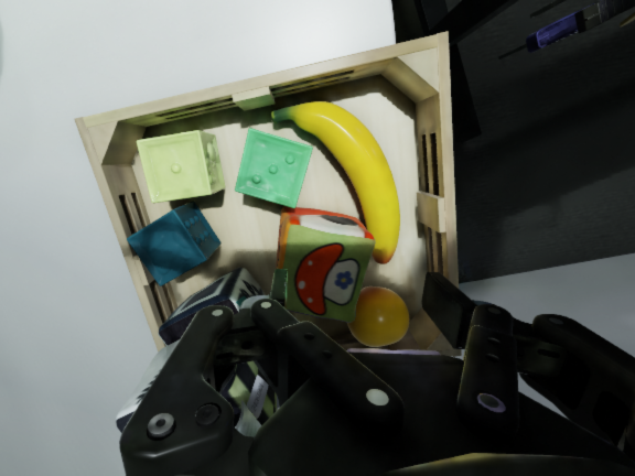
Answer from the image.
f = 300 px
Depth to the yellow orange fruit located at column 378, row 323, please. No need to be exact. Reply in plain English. The yellow orange fruit located at column 378, row 323 sits about 0.29 m away.
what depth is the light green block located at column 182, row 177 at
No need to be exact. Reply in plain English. It's roughly 0.24 m from the lens.
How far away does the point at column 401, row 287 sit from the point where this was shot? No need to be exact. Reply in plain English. The depth is 0.34 m.
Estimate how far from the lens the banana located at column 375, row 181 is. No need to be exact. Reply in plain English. Somewhere near 0.27 m.
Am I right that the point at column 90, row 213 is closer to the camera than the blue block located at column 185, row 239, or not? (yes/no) no
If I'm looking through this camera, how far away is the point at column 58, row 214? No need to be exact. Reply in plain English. Approximately 0.29 m.
